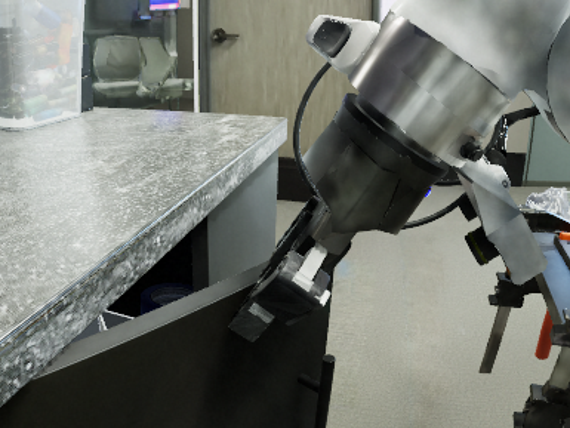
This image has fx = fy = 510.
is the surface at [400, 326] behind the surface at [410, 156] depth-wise Yes.
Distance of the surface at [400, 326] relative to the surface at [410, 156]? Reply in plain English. The distance of the surface at [410, 156] from the surface at [400, 326] is about 1621 millimetres.
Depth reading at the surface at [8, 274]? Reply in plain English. The camera is separated from the surface at [8, 274] by 276 millimetres.
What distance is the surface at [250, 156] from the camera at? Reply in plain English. The surface at [250, 156] sits 609 millimetres from the camera.
